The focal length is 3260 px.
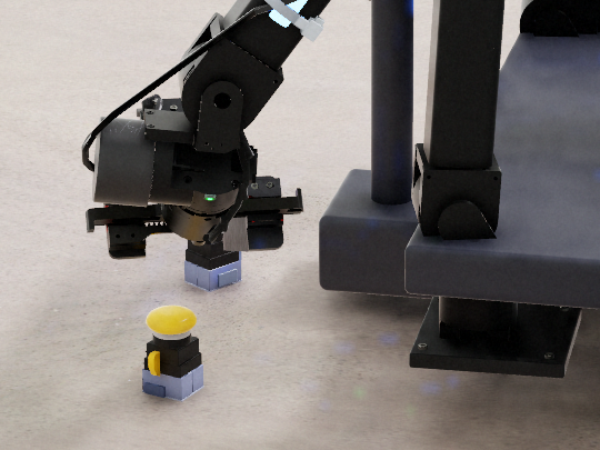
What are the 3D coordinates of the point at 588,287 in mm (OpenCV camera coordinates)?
(216, 47, 2445)

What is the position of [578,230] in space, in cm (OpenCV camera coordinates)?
(21.3, 0.4, 249.6)

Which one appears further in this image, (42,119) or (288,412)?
(42,119)

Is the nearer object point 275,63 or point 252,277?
point 275,63

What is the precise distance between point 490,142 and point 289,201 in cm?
19.6

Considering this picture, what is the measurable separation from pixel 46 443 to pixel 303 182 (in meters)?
0.614

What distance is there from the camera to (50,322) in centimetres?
278.3

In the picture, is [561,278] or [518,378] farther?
[518,378]

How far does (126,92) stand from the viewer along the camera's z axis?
3344 millimetres

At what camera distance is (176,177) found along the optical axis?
2.459 meters

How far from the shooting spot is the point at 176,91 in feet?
10.977

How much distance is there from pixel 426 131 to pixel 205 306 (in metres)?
0.390

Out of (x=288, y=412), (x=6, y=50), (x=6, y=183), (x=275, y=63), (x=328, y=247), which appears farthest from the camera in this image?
(x=6, y=50)

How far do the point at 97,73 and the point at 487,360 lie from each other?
3.302ft

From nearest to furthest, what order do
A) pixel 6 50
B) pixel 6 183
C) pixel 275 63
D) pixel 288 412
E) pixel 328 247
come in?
pixel 275 63 < pixel 288 412 < pixel 328 247 < pixel 6 183 < pixel 6 50

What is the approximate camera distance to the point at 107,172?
8.030ft

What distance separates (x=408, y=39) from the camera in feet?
9.019

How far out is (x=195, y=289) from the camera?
9.351 ft

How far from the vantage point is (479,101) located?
96.71 inches

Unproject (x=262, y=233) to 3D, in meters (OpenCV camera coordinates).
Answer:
(-0.030, 0.007, 2.594)

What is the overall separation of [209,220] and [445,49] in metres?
0.232

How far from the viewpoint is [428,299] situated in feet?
9.270

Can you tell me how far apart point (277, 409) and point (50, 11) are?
109.0 centimetres
